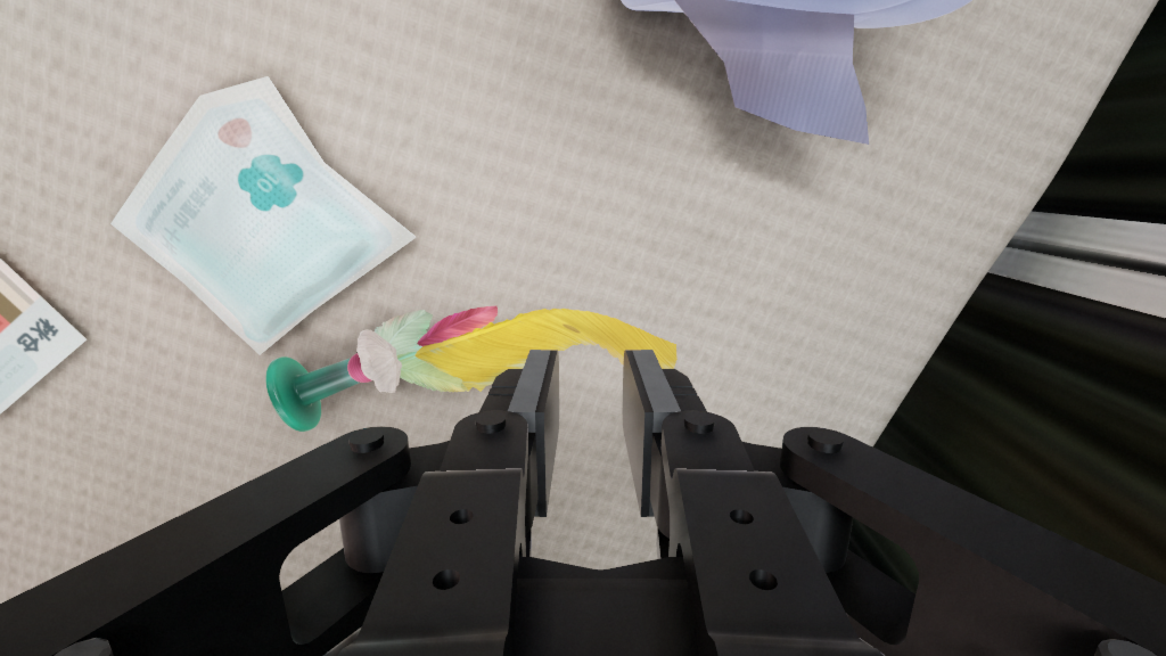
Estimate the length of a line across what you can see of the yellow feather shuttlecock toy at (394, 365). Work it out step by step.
Physical span ≈ 16.6 cm
Edge pixels: (266, 387), (630, 325)
Apparent span = sqrt((630 - 266)^2 + (387 - 325)^2) = 369 px
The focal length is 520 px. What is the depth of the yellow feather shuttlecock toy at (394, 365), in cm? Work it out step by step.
Depth = focal length * physical span / apparent span = 520 * 16.6 / 369 = 23.4 cm
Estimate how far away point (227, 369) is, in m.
0.26
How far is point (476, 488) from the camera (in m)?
0.06
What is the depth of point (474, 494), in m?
0.06
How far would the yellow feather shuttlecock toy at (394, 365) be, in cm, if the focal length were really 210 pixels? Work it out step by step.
Depth = focal length * physical span / apparent span = 210 * 16.6 / 369 = 9.4 cm
